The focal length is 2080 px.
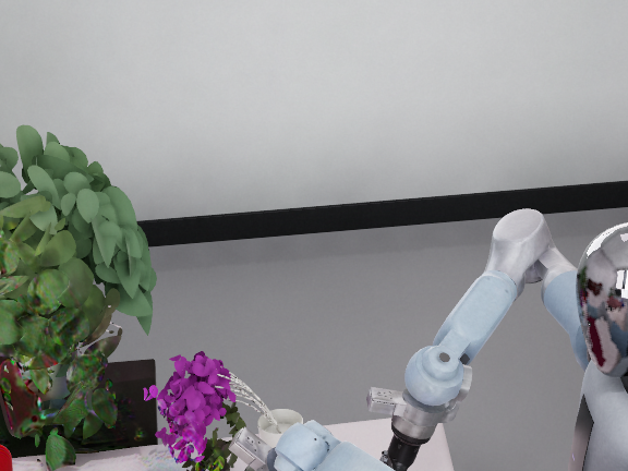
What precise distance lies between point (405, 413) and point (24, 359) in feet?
2.549

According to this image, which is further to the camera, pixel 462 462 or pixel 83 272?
pixel 462 462

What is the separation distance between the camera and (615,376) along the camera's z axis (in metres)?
3.093

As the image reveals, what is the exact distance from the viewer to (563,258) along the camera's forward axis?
3.587 m

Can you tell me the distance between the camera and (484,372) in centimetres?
494.5

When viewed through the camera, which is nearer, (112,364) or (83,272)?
(83,272)

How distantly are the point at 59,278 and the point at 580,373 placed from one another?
161.6cm

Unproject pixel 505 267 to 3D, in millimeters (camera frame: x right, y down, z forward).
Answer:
(328, 55, 3561)

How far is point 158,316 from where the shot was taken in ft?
17.161

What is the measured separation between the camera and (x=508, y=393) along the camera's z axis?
4866mm

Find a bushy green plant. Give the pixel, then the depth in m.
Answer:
(27, 251), 3.737 m

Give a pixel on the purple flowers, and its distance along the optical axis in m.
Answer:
(192, 408), 3.639 m

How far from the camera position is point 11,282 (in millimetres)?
3741

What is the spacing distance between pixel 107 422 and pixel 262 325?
4.395 feet

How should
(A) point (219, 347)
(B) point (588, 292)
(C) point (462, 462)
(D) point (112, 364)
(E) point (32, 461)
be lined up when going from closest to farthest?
(B) point (588, 292), (E) point (32, 461), (D) point (112, 364), (C) point (462, 462), (A) point (219, 347)

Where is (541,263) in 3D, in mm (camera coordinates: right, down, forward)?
(393, 48, 3589)

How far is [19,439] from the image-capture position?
3.967 metres

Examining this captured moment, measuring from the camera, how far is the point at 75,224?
12.604 feet

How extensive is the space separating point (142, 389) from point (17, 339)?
422mm
